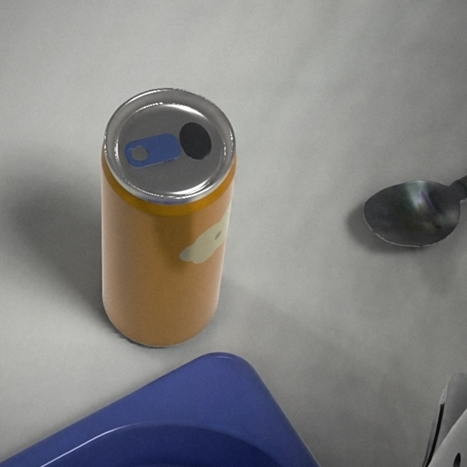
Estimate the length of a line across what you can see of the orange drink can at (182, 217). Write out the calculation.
Actual span ≈ 5.6 cm
Edge pixels: (101, 217), (228, 217)
Span in pixels = 228 - 101 = 127 px
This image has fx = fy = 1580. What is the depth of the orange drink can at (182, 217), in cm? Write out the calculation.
Distance = focal length · actual span / span in pixels = 1580 · 5.6 / 127 = 69.7 cm
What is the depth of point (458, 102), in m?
0.87
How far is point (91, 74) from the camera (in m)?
0.85
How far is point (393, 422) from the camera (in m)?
0.77
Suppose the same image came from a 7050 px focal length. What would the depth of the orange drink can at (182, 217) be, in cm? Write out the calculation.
Distance = focal length · actual span / span in pixels = 7050 · 5.6 / 127 = 310.9 cm
